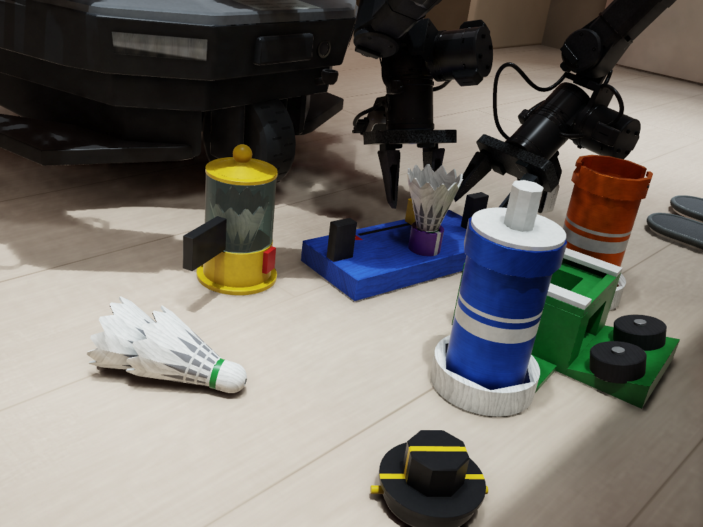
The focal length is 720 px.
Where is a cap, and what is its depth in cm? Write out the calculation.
Location: (425, 482)
Edge pixels: (394, 447), (471, 516)
Apparent span = √((471 - 394)² + (516 - 447)²) = 103 px
Actual span ≈ 7.8 cm
Depth = focal length × actual span / apparent span = 720 × 7.8 / 103 = 54.5 cm
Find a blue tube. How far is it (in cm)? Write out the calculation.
Location: (489, 325)
Edge pixels: (458, 298), (540, 317)
Apparent span = √((540 - 458)² + (317 - 298)²) = 84 px
Actual span ≈ 7.1 cm
Depth = focal length × actual span / apparent span = 720 × 7.1 / 84 = 60.9 cm
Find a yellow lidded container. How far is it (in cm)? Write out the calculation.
Location: (232, 250)
Edge pixels: (229, 295), (230, 157)
Apparent span = √((230 - 229)² + (295 - 157)²) = 138 px
Actual span ≈ 14.4 cm
Depth = focal length × actual span / apparent span = 720 × 14.4 / 138 = 75.1 cm
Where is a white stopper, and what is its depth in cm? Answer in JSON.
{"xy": [528, 232], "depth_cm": 58.9}
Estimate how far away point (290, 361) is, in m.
0.670
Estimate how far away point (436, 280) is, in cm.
85.0
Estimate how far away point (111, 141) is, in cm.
90.5
